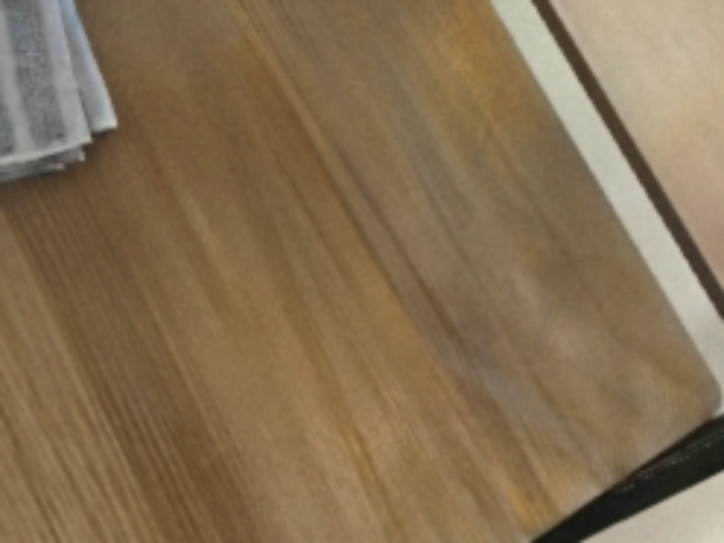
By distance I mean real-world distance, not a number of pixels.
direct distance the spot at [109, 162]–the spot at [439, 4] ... 24.2cm
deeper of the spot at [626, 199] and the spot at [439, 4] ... the spot at [626, 199]
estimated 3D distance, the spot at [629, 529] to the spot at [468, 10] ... 88.4cm
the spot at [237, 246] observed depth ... 72.9cm
